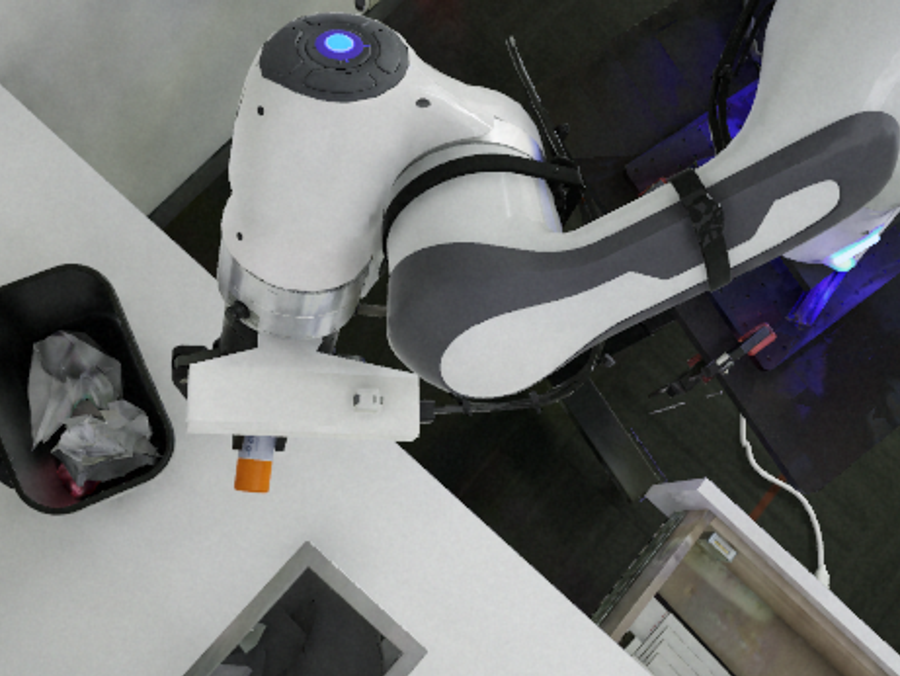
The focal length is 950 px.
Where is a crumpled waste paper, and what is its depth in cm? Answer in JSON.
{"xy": [81, 364], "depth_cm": 85.6}
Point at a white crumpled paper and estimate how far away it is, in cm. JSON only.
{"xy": [106, 450], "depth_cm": 82.9}
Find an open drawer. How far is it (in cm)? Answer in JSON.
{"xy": [766, 624], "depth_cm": 119.5}
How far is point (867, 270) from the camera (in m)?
1.190
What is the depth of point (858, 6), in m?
0.431
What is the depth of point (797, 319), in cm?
114.2
